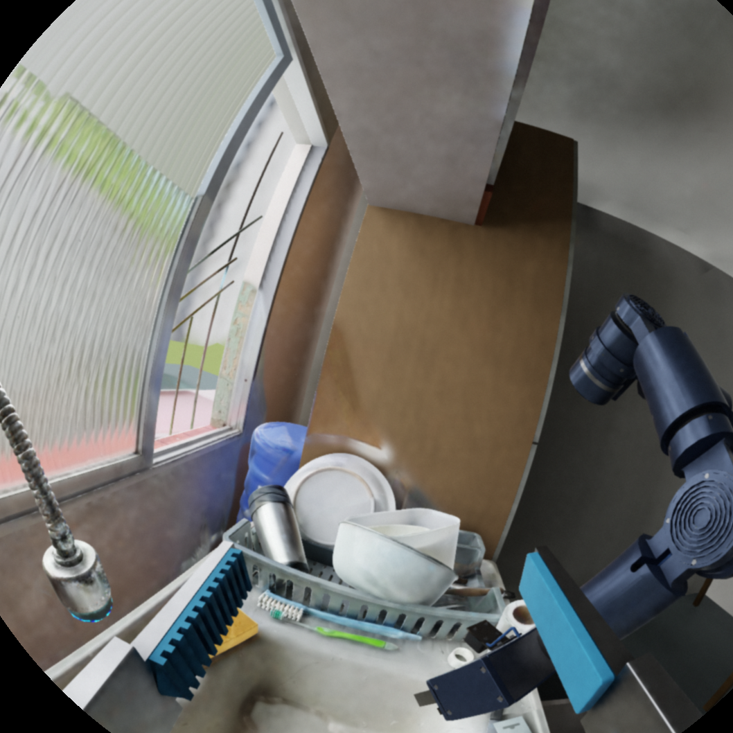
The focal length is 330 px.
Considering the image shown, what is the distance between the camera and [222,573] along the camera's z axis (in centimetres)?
7.0

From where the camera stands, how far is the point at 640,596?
0.11 m

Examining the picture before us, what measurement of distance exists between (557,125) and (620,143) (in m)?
0.32

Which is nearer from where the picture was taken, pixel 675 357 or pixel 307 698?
pixel 675 357

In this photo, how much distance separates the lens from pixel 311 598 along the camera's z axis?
0.41 m

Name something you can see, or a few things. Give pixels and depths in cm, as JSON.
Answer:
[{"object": "ribbed window", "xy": [162, 341], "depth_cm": 58.2}, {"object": "blue brush", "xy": [265, 600], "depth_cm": 39.3}, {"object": "large white bowl", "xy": [376, 575], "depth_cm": 38.7}, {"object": "flexible metal tap", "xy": [93, 564], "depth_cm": 13.8}, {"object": "green toothbrush", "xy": [339, 634], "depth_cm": 36.4}]

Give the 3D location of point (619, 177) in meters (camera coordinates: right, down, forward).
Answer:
(1.292, -0.979, 1.126)

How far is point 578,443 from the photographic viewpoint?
1.50 metres

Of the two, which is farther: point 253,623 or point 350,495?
point 350,495

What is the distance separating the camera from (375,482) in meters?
0.66

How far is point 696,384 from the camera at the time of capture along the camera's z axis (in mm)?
163

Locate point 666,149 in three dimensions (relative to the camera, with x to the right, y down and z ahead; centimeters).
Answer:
(131.9, -96.5, 77.5)

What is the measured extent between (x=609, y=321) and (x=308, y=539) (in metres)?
0.61

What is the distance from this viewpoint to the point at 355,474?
65.2 cm

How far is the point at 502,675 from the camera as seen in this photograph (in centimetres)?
13.2

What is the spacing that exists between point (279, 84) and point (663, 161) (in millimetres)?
1669

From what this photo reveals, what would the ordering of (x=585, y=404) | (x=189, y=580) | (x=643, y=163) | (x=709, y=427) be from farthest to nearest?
(x=585, y=404) > (x=643, y=163) > (x=709, y=427) > (x=189, y=580)

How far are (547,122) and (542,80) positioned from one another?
0.26 m
